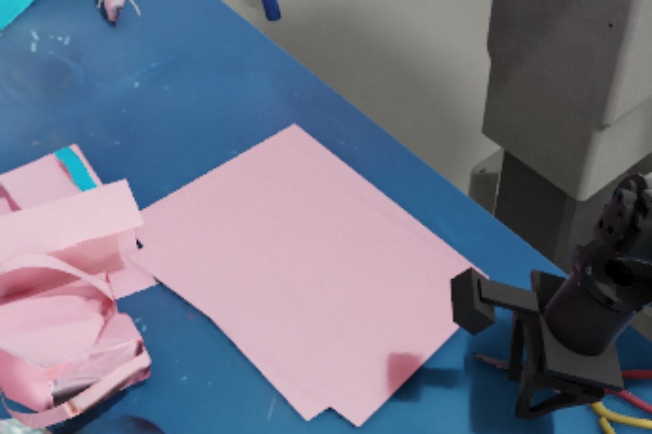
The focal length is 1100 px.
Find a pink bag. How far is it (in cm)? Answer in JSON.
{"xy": [48, 349], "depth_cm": 93.1}
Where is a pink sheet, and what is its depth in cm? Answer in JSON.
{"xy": [395, 211], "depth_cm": 111.9}
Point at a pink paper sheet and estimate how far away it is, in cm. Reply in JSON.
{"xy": [302, 277], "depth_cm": 105.3}
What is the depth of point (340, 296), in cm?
103.8
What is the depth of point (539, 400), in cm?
97.2
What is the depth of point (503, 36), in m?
1.234
